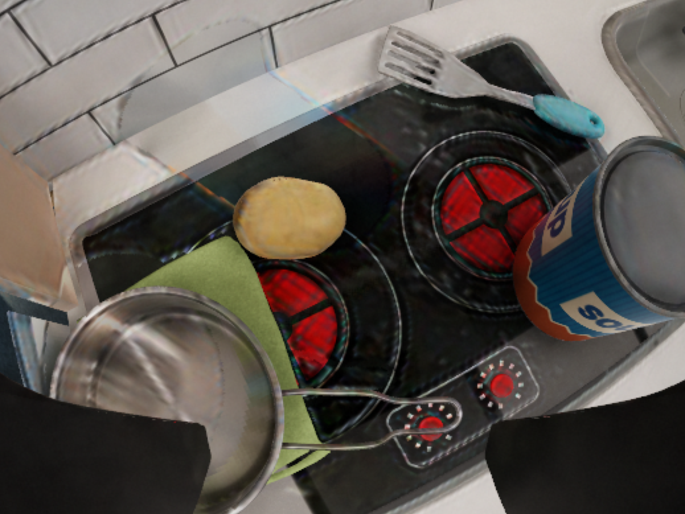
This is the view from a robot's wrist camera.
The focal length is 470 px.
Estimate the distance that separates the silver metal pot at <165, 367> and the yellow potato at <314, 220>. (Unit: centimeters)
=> 9.4 centimeters
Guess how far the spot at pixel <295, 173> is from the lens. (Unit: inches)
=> 8.8 inches
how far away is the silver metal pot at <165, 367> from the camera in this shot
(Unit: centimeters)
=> 19.7 centimeters
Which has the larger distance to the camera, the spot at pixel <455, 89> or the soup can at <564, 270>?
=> The spot at pixel <455, 89>
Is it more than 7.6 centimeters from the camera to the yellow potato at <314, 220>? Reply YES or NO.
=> YES
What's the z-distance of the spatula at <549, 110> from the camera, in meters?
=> 0.220 meters
